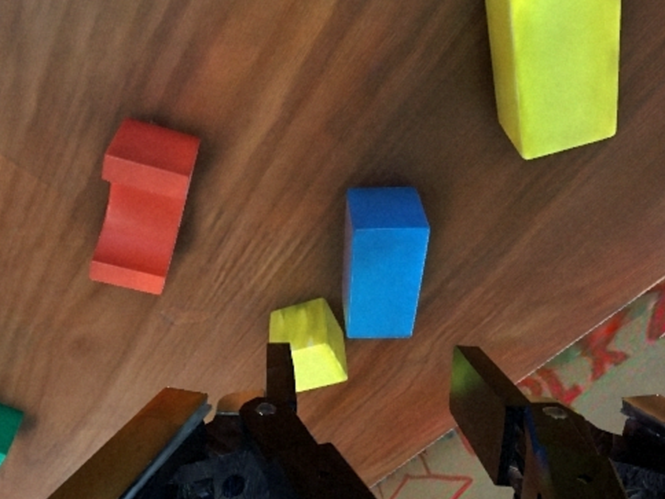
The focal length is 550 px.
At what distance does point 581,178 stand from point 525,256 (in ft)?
0.139

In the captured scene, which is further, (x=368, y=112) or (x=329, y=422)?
(x=329, y=422)

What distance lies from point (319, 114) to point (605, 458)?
5.71 inches

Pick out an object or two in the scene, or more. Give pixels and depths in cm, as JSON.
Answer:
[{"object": "long yellow block", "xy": [543, 7], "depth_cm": 15.8}, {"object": "blue rectangular block", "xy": [395, 270], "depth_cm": 21.7}]

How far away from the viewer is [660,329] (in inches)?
11.32

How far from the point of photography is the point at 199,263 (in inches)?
9.71

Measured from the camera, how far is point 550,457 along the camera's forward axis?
0.099 m

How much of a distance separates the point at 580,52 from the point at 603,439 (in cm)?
10.7

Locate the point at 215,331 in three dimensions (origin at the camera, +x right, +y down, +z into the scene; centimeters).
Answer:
(-6.1, 4.3, 27.6)

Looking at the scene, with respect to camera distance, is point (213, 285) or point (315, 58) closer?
point (315, 58)

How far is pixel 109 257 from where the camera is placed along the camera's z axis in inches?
8.18

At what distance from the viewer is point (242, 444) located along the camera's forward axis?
0.112 meters

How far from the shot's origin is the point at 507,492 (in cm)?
32.8

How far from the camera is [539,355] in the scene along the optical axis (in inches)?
11.85

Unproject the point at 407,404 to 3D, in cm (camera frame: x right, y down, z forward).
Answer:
(4.2, 9.0, 32.4)

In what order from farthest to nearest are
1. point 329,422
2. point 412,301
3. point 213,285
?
1. point 329,422
2. point 213,285
3. point 412,301

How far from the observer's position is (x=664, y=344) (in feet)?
0.934

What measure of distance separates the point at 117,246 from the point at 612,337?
0.830 ft
